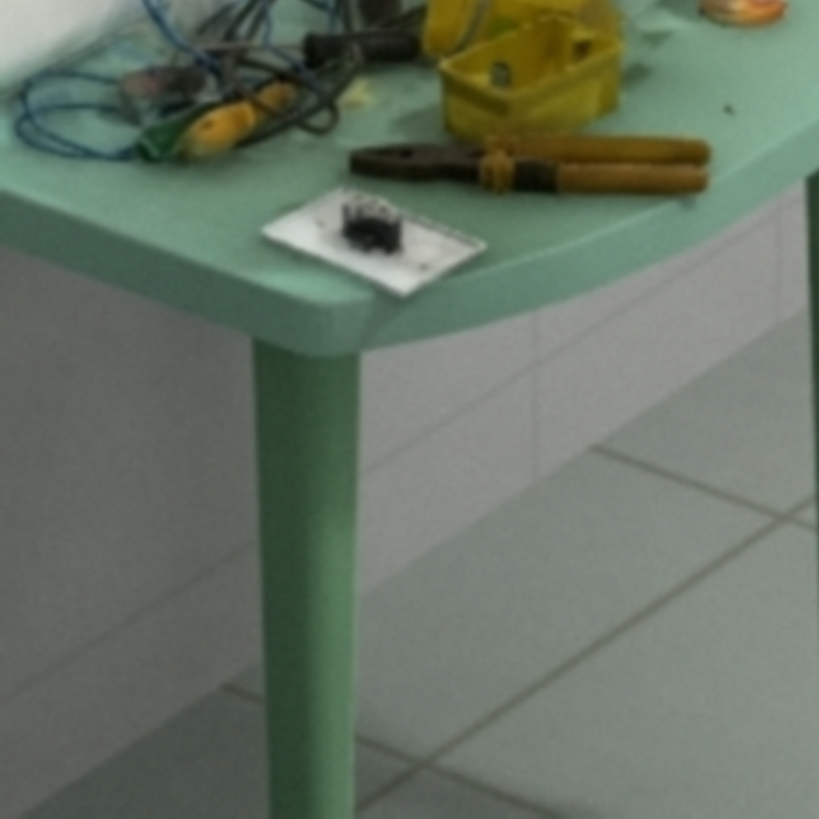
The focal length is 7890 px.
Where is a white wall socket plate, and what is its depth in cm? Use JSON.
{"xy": [432, 250], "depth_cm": 476.5}
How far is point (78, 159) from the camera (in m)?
4.862
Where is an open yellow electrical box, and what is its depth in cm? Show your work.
Pixel: (540, 64)
Opposite edges: (441, 85), (619, 68)
Span in pixels = sqrt((619 - 441)^2 + (85 - 68)^2) = 179 px
True span ≈ 11.4 cm
Depth = focal length * true span / span in pixels = 7890 * 11.4 / 179 = 502.5 cm
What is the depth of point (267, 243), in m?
4.771
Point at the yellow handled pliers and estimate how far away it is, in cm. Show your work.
Pixel: (565, 152)
Opposite edges: (350, 162), (706, 162)
Span in pixels = 706 - 350 = 356 px
True span ≈ 21.9 cm
Depth = focal length * true span / span in pixels = 7890 * 21.9 / 356 = 485.4 cm
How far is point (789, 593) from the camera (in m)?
5.939
